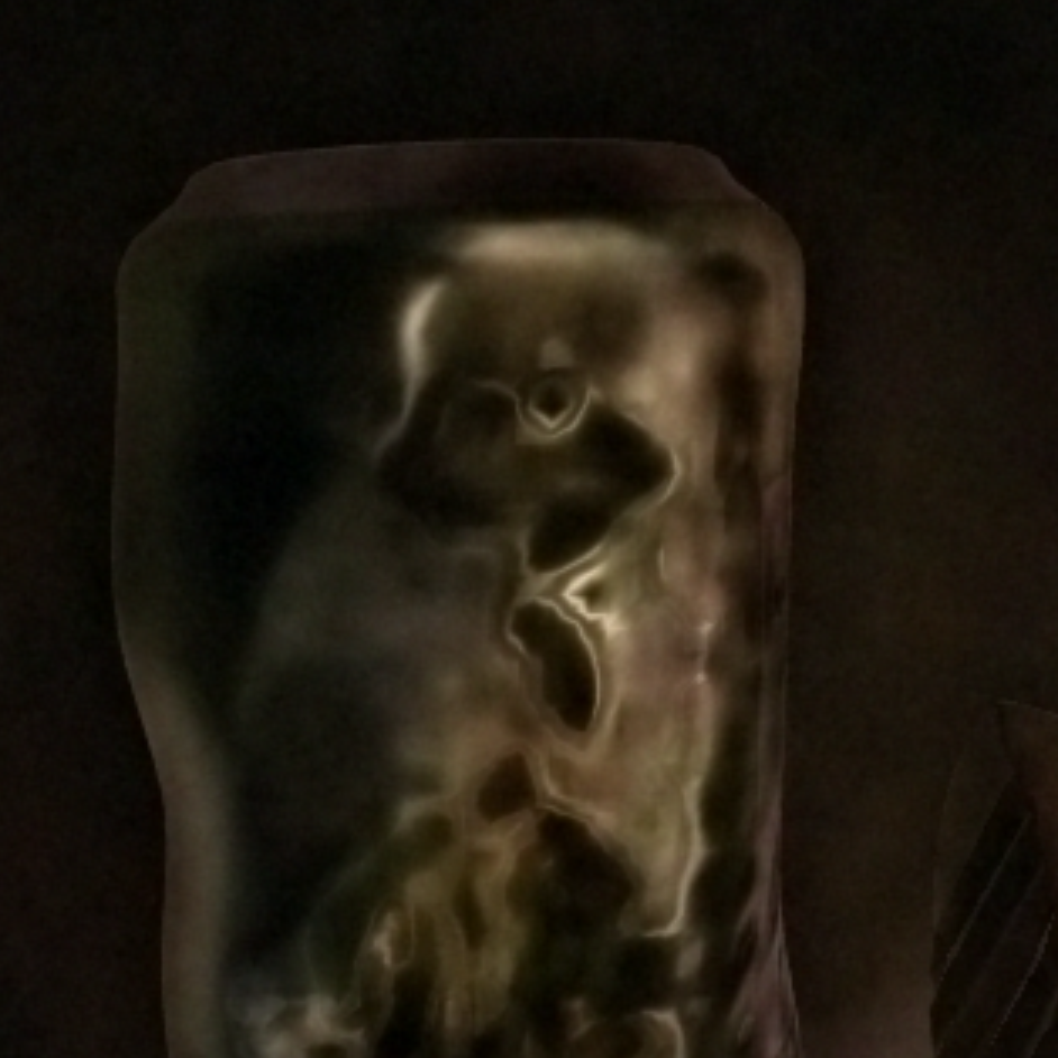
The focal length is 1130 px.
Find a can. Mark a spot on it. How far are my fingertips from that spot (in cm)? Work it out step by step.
Where the fingertips would meet: at (458, 761), depth ≈ 11.5 cm
Can: at (453, 618), depth ≈ 9.0 cm
Forward = object depth - fingertip depth = 9.0 - 11.5 = -2.5 cm
Right of the fingertips ≈ 0.1 cm
Down from the fingertips ≈ -1.8 cm
Distance = √(forward² + right² + down²) = √((-2.5)² + 0.1² + (-1.8)²) = 3.1 cm
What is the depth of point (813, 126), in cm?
13.6
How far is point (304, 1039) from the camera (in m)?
0.100
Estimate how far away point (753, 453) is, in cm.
9.3
